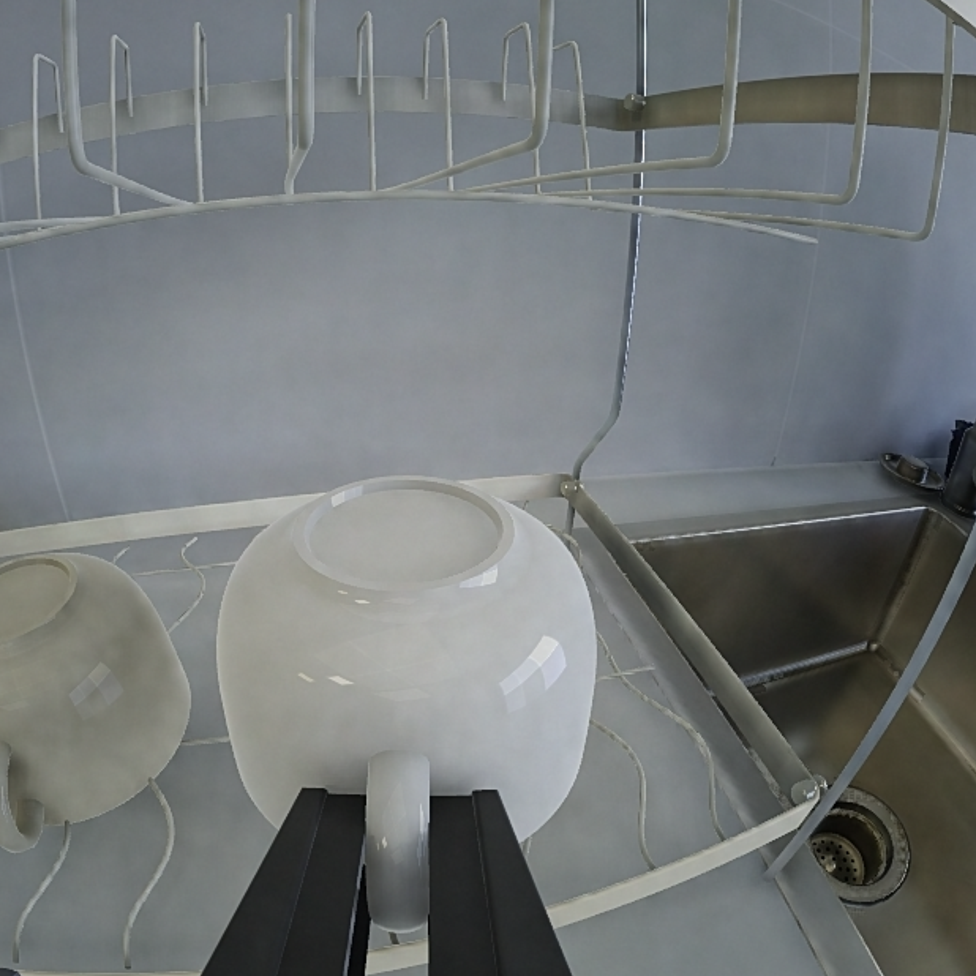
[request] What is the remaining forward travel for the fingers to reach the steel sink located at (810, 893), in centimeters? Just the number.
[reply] 7
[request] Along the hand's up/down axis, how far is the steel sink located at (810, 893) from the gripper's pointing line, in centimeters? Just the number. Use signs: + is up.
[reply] -9
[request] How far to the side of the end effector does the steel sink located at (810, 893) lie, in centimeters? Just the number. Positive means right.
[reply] +15
